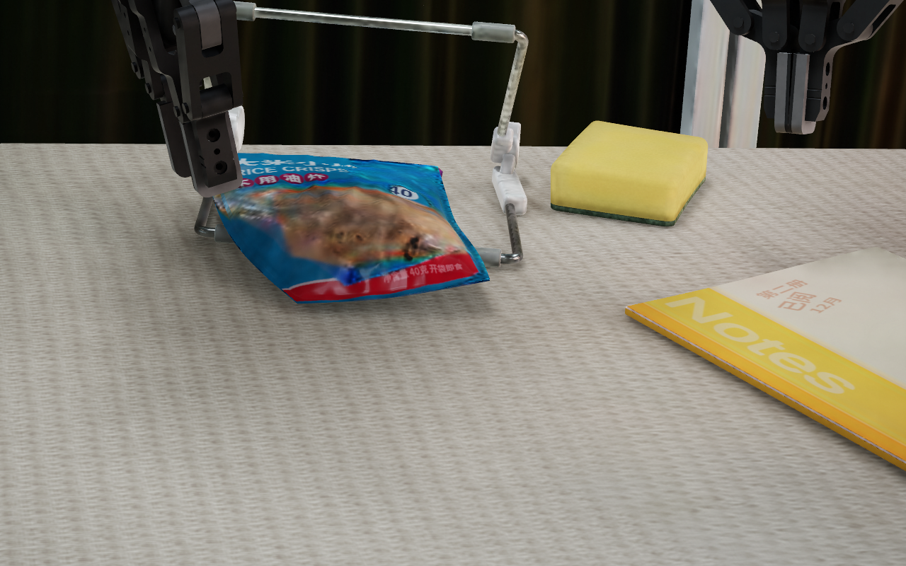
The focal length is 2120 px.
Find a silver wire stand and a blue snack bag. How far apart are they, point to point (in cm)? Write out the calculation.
Silver wire stand: pixel (507, 197), depth ≈ 112.9 cm
Blue snack bag: pixel (338, 204), depth ≈ 101.8 cm
Difference across the image ≈ 8.4 cm
Depth difference = 112.9 - 101.8 = 11.1 cm
Straight-line distance = sqrt(difference across the image^2 + depth difference^2) = sqrt(8.4^2 + 11.1^2) = 13.9 cm
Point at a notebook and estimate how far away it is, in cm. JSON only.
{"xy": [851, 312], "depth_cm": 97.7}
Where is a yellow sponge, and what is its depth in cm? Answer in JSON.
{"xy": [633, 178], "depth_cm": 112.8}
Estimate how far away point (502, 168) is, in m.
1.17
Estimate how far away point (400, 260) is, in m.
0.98
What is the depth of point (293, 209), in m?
1.02
